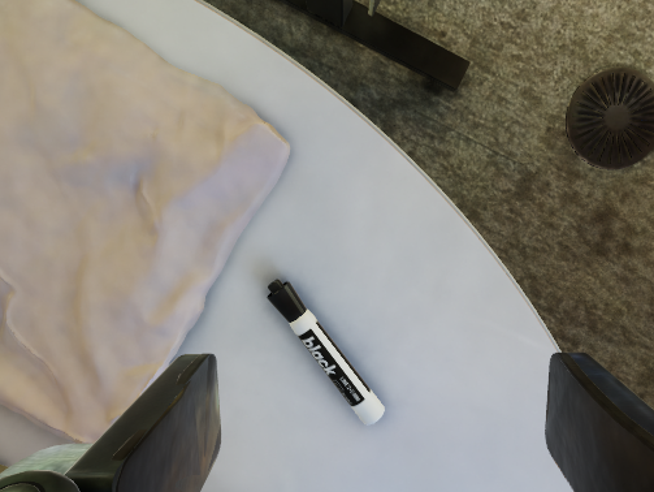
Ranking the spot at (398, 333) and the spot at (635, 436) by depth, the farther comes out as the spot at (398, 333).
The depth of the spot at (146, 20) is 11.9 inches.
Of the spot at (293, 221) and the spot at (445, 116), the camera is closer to the spot at (293, 221).
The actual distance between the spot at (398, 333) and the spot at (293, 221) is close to 4.3 inches.
